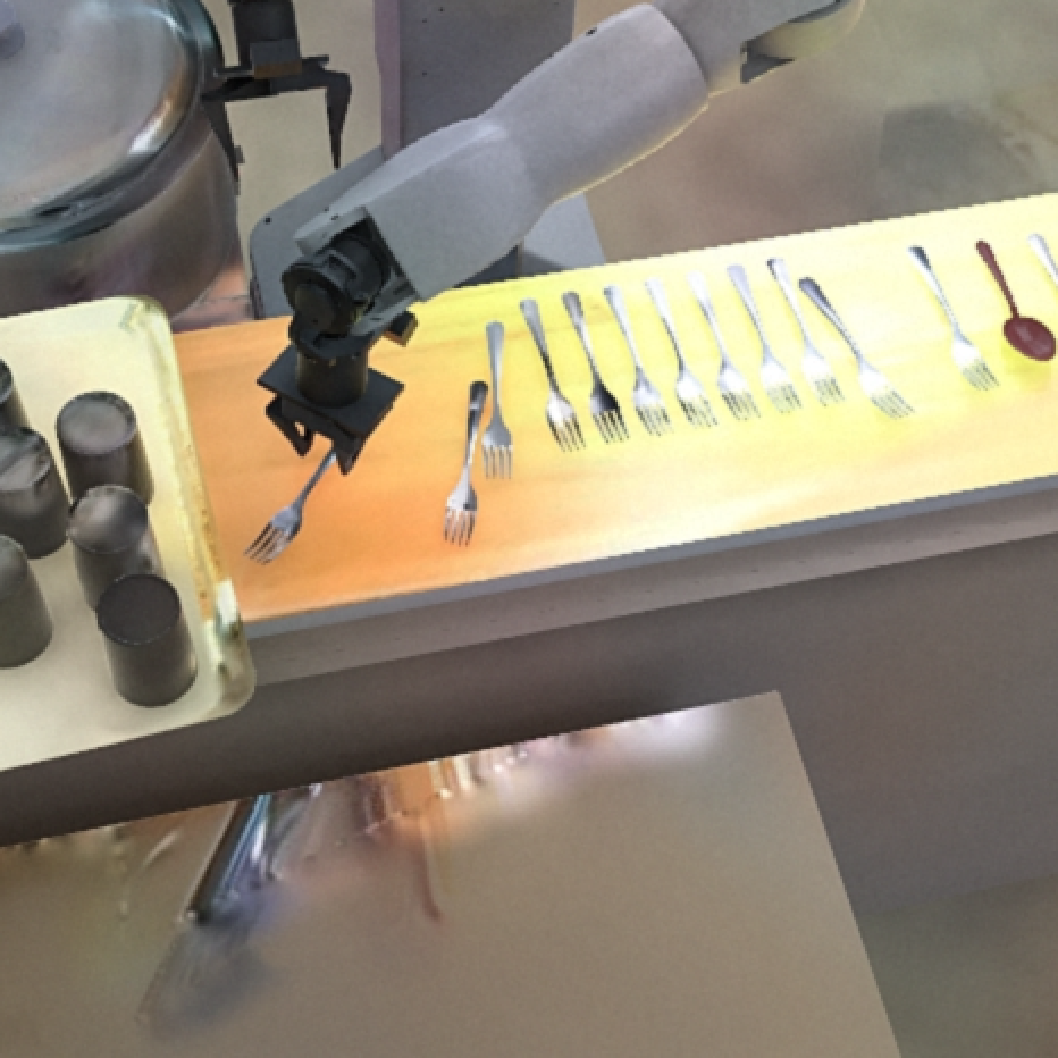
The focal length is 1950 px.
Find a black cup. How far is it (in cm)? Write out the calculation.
Location: (162, 632)
Endpoints: (104, 650), (188, 629)
Apparent span = √((188 − 104)² + (650 − 629)²) = 87 px
Physical span ≈ 6.6 cm
Distance from the camera = focal length × physical span ÷ apparent span = 1950 × 6.6 ÷ 87 = 147.9 cm
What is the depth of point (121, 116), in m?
1.798
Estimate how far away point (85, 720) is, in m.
1.559
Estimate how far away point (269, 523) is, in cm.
166.2
